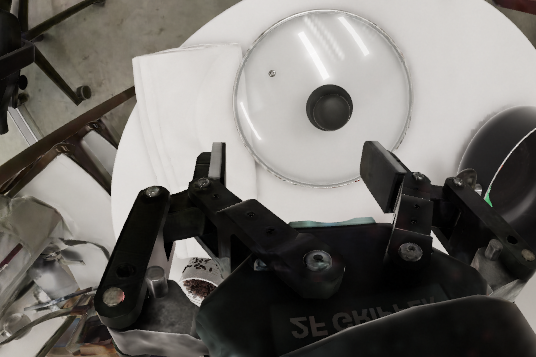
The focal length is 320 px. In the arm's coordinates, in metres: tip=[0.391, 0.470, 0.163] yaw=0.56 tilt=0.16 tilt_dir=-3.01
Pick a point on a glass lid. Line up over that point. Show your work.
Glass lid: at (305, 127)
Where the gripper would land: (285, 77)
Gap right in the picture ≈ 0.028 m
Gap up in the picture ≈ -0.062 m
Picture right, in the arm's axes = (cos(yaw), sin(yaw)) = (cos(0.56), sin(0.56)) = (0.847, 0.531)
Picture up, in the arm's axes = (-sin(yaw), cos(yaw)) = (-0.531, 0.847)
Move = gap right × picture right + gap up × picture up = 0.028 × (0.847, 0.531) + (-0.062) × (-0.531, 0.847) = (0.057, -0.038) m
New position = tip + move = (0.391, 0.470) + (0.057, -0.038) = (0.448, 0.432) m
Distance to move = √(0.057² + (-0.038)²) = 0.069 m
Lined up before moving (within 0.02 m)? 0.069 ≥ 0.02, so no
